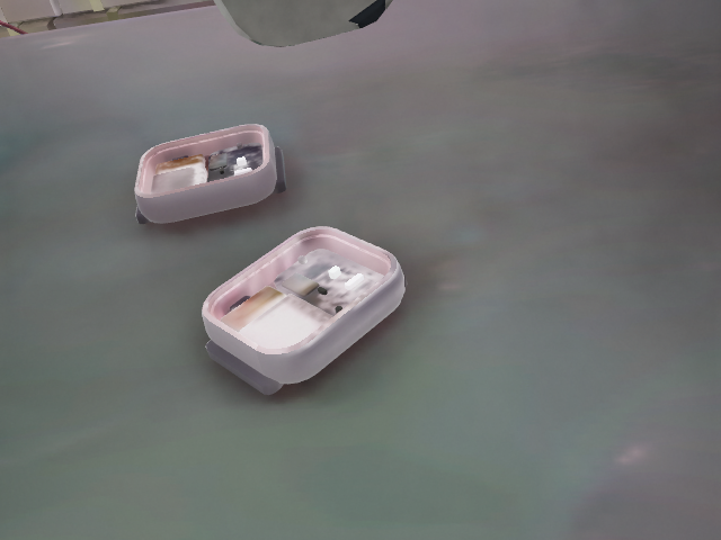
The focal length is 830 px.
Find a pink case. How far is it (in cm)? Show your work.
Position in the image: (203, 176)
Endpoints: (135, 190), (283, 156)
Size in pixels = sqrt((283 - 135)**2 + (190 - 156)**2) = 152 px
Real size ~ 5.0 cm
Distance from the camera = focal length * real size / size in pixels = 830 * 5.0 / 152 = 27.3 cm
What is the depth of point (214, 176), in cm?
27.4
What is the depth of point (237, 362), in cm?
20.2
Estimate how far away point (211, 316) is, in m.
0.20
